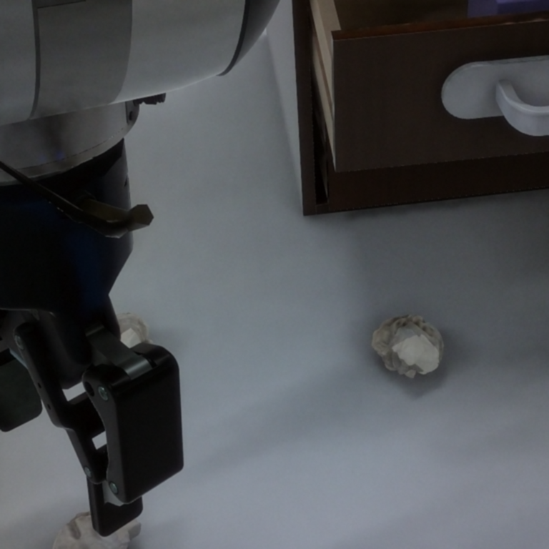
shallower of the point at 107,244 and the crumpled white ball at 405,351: The point at 107,244.
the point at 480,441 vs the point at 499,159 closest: The point at 480,441.
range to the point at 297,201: 709 millimetres.
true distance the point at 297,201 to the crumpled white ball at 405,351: 184 millimetres.
